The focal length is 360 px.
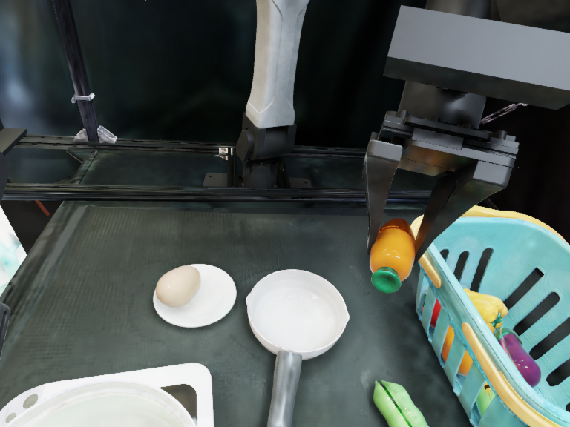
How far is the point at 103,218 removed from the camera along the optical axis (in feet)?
1.85

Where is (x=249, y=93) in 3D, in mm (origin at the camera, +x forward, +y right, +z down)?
(753, -74, -250)

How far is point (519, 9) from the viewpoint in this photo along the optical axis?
198 millimetres

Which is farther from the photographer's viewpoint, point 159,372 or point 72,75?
point 72,75

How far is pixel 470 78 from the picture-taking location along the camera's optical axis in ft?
0.57

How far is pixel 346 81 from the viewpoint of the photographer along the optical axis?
72.0cm

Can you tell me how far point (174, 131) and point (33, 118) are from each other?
0.27 meters

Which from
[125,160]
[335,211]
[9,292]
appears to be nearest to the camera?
[9,292]

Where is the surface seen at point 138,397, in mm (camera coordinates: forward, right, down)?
(218, -87, 110)

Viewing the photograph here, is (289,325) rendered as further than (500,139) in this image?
Yes

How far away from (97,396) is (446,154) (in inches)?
9.93

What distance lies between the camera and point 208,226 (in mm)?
574

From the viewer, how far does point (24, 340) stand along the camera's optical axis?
1.297 feet

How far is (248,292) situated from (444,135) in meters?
0.34

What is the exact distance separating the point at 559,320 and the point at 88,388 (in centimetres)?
46.7

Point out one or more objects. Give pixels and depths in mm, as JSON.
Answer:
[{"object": "white frying pan", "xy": [312, 305], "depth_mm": 466}, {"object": "round food", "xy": [179, 283], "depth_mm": 419}, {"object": "green vegetable", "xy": [382, 403], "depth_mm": 354}, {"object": "orange carrot", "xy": [389, 246], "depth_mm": 281}]

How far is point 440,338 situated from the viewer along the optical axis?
1.298ft

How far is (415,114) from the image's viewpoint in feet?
0.80
